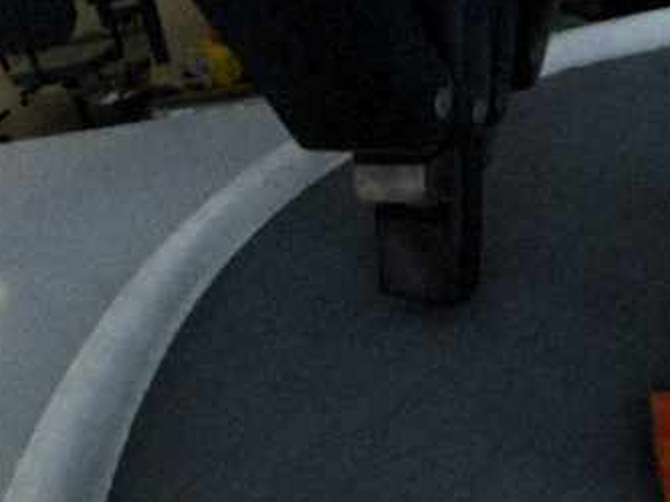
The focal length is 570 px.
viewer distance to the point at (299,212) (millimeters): 198
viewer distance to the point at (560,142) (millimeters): 220
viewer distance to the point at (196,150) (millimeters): 324
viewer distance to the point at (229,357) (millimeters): 136
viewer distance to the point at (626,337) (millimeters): 130
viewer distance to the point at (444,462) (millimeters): 105
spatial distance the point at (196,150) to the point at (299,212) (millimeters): 147
